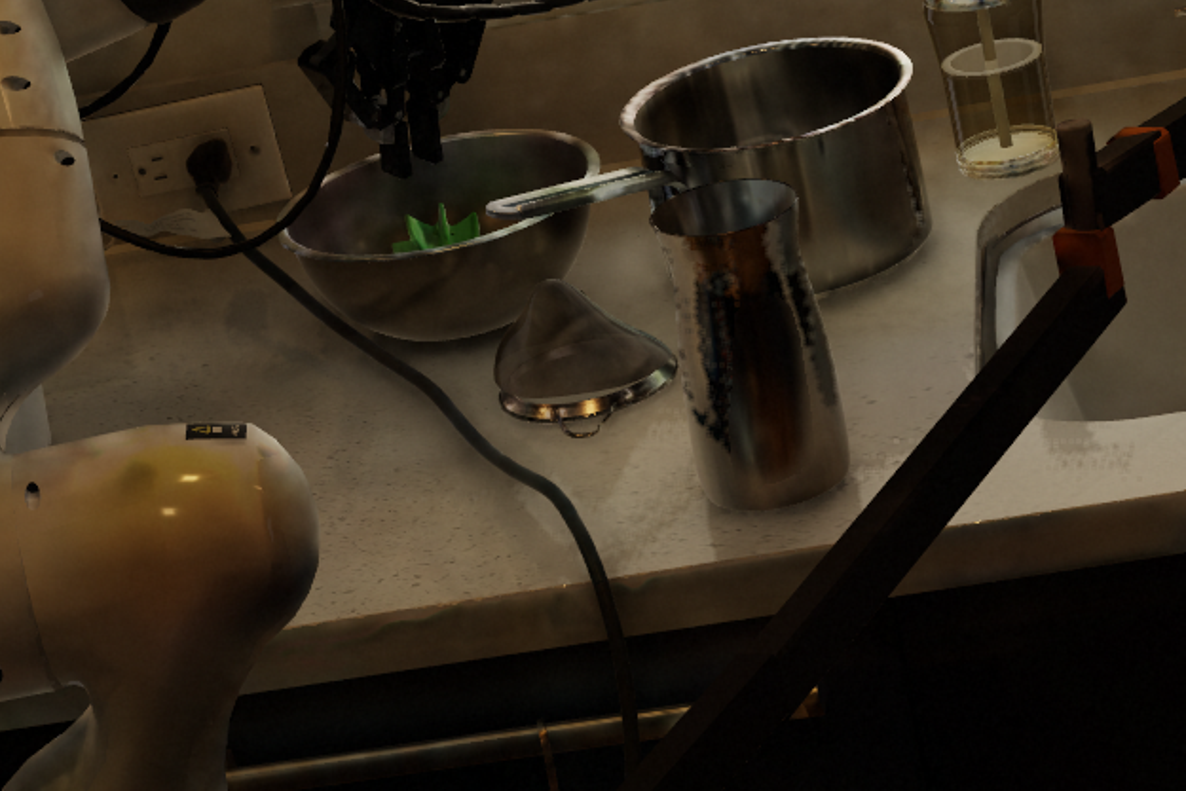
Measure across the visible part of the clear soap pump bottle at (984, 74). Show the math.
Actual size ≈ 6.3 cm
Edges: (943, 80), (1047, 65)
Apparent size = √((1047 − 943)² + (80 − 65)²) = 105 px
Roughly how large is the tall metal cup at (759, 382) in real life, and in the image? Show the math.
Actual size ≈ 17.8 cm
Edges: (723, 180), (782, 508)
Apparent size = √((782 − 723)² + (508 − 180)²) = 333 px
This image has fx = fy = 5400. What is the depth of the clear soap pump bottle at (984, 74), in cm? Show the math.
Distance = focal length × actual size / apparent size = 5400 × 6.3 / 105 = 324.0 cm
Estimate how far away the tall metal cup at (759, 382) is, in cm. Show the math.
Distance = focal length × actual size / apparent size = 5400 × 17.8 / 333 = 288.6 cm
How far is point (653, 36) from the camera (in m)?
3.40
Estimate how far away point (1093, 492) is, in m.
2.81
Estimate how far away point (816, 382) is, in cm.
286.0
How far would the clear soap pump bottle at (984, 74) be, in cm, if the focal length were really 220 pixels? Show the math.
Distance = focal length × actual size / apparent size = 220 × 6.3 / 105 = 13.2 cm
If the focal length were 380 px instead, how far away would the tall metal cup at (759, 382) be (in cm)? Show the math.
Distance = focal length × actual size / apparent size = 380 × 17.8 / 333 = 20.3 cm
